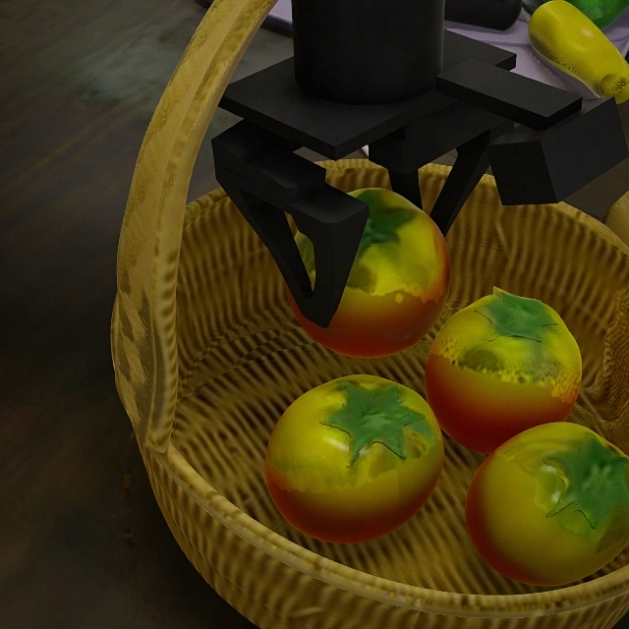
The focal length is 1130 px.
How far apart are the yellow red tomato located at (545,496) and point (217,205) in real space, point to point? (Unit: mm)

around 193 mm

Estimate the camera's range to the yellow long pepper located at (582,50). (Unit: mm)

around 744 mm

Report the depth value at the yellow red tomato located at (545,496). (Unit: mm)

around 434 mm

